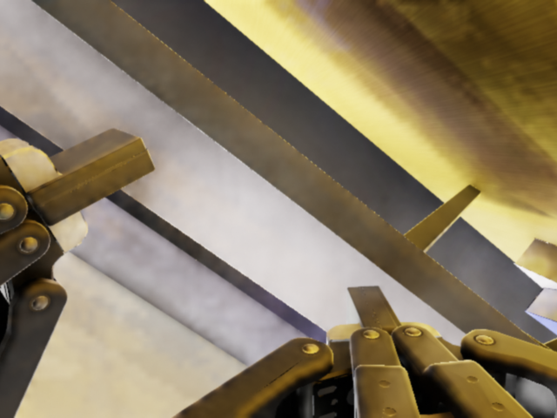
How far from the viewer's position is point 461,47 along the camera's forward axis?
0.801ft

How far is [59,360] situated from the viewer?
30.4 cm

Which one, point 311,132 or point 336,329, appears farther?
point 311,132

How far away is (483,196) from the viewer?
47.4 centimetres

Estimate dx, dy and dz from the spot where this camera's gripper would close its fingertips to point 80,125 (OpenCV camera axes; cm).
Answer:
(-11.4, -7.4, 0.8)

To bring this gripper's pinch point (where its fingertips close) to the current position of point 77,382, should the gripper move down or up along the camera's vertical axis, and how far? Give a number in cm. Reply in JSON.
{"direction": "down", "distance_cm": 7.8}

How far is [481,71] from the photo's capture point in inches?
9.92

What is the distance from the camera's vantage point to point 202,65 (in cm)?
67.6

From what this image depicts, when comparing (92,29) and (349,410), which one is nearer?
(349,410)

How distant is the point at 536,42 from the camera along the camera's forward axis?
197 millimetres

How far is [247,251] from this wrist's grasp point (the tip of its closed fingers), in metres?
0.06

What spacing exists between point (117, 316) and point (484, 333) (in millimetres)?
357

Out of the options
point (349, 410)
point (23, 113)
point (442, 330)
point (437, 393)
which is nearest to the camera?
point (437, 393)

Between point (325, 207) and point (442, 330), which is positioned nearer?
point (325, 207)

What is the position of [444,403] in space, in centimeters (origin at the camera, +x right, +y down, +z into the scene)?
(3.7, 4.3, 9.3)

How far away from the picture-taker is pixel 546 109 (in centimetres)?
23.9

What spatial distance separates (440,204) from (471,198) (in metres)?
0.28

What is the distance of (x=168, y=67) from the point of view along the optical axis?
5.65 inches

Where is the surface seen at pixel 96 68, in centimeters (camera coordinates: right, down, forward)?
(-7.3, -5.6, 17.5)

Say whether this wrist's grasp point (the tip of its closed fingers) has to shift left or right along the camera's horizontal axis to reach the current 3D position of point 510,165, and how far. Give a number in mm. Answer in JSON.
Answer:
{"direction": "right", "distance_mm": 156}

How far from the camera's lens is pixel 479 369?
3.80 inches

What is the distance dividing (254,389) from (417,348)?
0.04m

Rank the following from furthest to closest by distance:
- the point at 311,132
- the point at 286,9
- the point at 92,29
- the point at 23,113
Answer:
the point at 311,132 → the point at 286,9 → the point at 23,113 → the point at 92,29

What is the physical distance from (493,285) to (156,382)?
61.5 centimetres

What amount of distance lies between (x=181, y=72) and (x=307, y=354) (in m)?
0.10

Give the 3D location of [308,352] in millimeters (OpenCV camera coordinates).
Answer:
(8, 39, 116)

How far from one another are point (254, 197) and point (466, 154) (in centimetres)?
27.7
